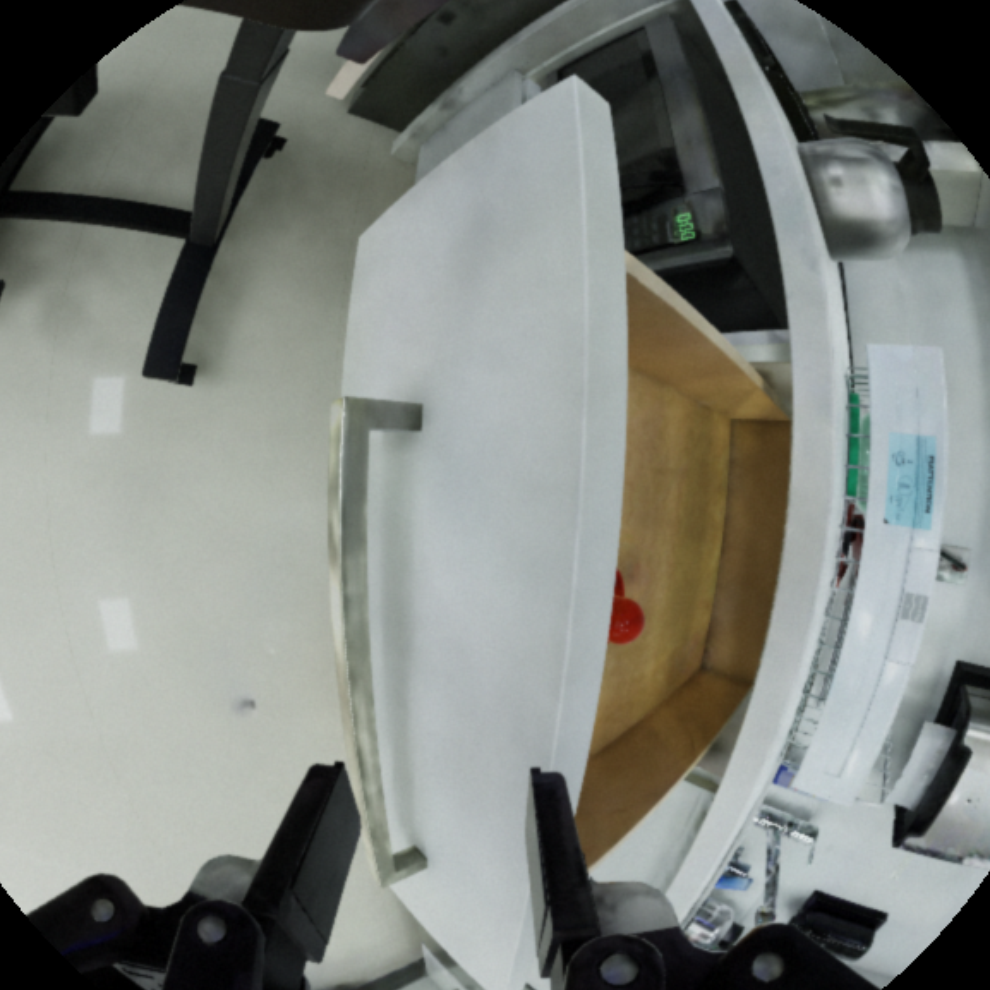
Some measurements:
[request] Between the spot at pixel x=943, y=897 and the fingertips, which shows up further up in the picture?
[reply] the fingertips
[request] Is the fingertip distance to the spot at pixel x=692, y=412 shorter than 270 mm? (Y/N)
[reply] N
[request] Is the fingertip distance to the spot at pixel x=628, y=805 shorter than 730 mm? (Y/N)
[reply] Y
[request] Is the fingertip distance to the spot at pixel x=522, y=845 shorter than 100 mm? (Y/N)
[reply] Y
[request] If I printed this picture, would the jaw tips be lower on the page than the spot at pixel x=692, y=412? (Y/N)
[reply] Y
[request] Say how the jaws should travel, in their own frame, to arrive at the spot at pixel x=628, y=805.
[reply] right: 130 mm, then down: 223 mm, then forward: 183 mm
